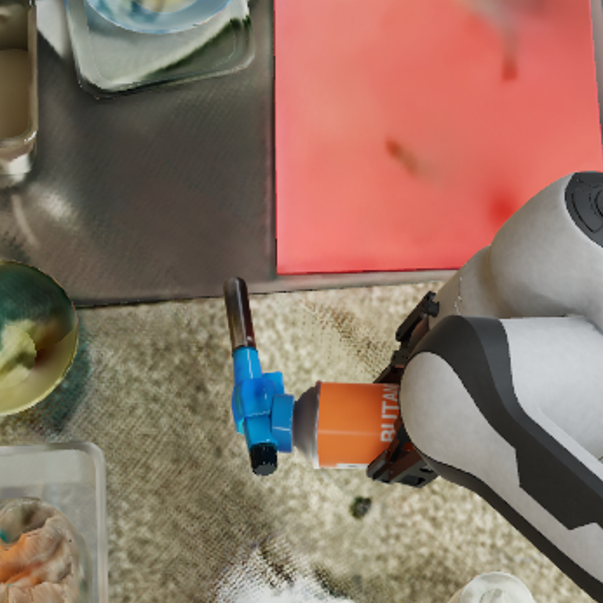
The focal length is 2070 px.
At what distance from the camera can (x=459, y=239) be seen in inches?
69.31

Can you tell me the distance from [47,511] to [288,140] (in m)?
0.39

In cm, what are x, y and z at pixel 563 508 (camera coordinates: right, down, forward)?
(14.6, 11.5, 115.3)

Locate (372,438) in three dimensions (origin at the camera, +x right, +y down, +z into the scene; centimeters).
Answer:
(5.1, 10.0, 150.7)

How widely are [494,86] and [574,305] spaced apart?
1.873 ft

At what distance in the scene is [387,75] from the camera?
1832mm

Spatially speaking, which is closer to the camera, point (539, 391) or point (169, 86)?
point (539, 391)

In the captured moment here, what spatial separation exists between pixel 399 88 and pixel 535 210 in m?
0.56

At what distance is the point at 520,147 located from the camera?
1796mm

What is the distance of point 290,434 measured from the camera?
152.2 centimetres

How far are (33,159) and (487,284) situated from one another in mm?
596

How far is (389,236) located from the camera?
5.790ft

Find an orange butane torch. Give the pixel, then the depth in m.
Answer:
(356, 422), 1.507 m

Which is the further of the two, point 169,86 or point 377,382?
point 169,86

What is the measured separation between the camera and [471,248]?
175.7cm

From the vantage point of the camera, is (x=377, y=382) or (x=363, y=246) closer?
(x=377, y=382)

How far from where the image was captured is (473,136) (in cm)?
180.2

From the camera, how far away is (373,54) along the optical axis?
1.84 meters
